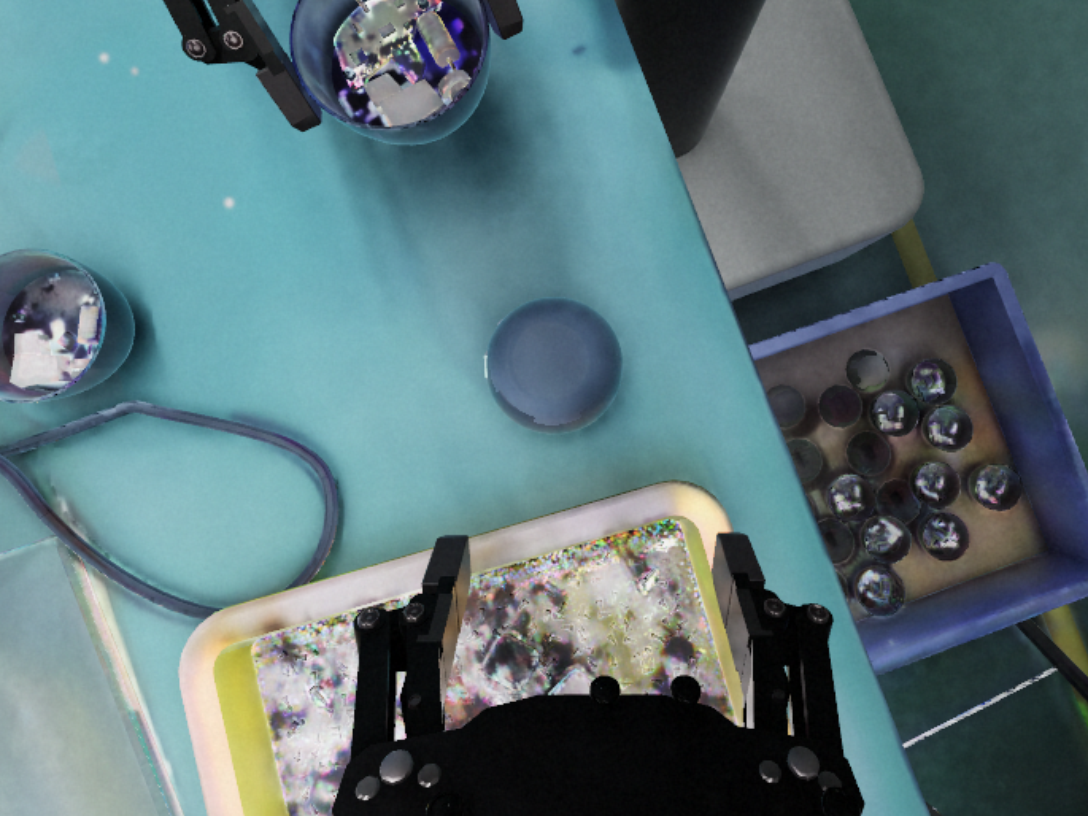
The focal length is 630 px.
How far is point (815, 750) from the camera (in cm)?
11.6
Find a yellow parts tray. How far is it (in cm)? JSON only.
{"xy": [210, 704], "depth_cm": 24.2}
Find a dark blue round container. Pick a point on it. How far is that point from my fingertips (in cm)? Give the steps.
Where the fingertips would meet: at (592, 553), depth ~ 17.8 cm
Dark blue round container: at (366, 10), depth ~ 20.9 cm
Ahead = object depth - fingertip depth = 20.9 - 17.8 = 3.1 cm
Right of the fingertips ~ -7.6 cm
Down from the fingertips ~ -17.0 cm
Straight-line distance = sqrt(ahead**2 + right**2 + down**2) = sqrt(3.1**2 + (-7.6)**2 + (-17.0)**2) = 18.9 cm
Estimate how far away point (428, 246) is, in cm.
28.8
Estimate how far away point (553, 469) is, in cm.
28.0
